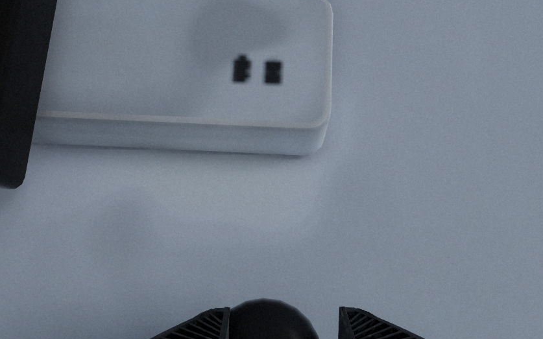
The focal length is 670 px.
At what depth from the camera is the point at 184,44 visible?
0.268m

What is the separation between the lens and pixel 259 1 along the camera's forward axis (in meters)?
0.274

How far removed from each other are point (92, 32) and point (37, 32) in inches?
1.33

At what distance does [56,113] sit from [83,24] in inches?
1.54

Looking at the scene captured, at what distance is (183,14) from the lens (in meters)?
0.272

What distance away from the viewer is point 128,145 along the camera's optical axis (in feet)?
0.936

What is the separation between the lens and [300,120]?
10.18 inches

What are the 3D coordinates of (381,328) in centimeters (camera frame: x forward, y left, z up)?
(19.0, -3.1, -4.5)

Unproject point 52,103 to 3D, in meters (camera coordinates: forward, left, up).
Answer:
(0.260, 0.085, 0.026)

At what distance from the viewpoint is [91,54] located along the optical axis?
266mm

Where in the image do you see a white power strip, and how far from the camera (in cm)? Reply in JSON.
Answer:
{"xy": [185, 52], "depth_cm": 26.7}

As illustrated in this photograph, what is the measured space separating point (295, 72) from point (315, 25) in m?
0.022

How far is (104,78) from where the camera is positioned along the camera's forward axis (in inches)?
10.36

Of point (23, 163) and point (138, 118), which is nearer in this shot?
point (23, 163)

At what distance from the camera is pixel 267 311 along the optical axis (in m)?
0.196

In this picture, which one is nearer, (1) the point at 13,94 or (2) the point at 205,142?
(1) the point at 13,94
